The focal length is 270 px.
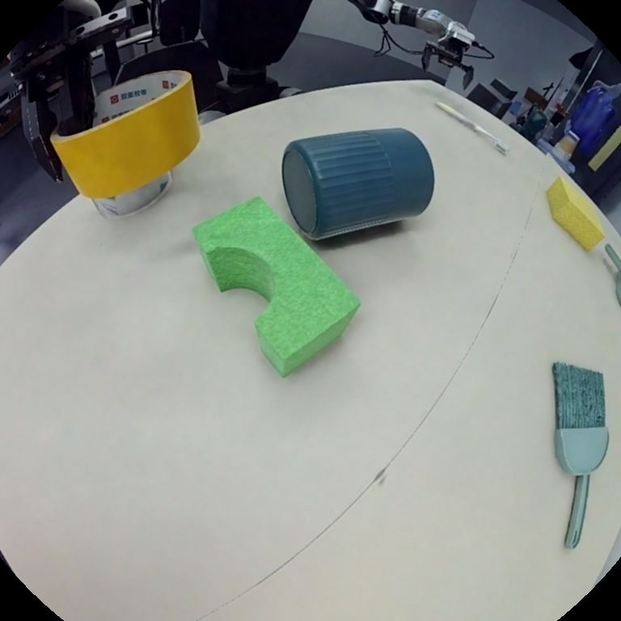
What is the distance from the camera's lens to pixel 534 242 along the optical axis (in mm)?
264

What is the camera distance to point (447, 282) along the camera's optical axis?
0.213m

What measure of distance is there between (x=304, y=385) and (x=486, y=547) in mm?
195

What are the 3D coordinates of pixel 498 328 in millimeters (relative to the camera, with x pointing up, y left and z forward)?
(-16, -164, 199)

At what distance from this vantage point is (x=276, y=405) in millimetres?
158

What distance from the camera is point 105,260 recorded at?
0.617 feet

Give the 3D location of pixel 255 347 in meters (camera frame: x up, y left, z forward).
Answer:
(-0.024, 0.035, 0.173)

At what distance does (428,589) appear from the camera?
0.344 feet

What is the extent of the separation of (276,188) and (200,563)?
0.303 meters

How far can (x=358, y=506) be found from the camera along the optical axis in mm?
135

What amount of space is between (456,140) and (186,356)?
495mm

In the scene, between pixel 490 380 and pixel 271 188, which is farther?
pixel 271 188

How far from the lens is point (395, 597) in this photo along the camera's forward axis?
4.05 inches

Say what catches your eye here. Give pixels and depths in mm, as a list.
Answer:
- mug [340, 169]: 153 mm
- yellow tape roll [123, 136]: 84 mm
- small teal brush [590, 436]: 149 mm
- yellow block [585, 230]: 270 mm
- green block [243, 257]: 154 mm

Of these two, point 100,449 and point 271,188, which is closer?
point 100,449

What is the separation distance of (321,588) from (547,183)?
0.695 metres

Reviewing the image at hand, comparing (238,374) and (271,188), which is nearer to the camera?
(238,374)

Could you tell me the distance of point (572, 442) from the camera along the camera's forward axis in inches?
5.78
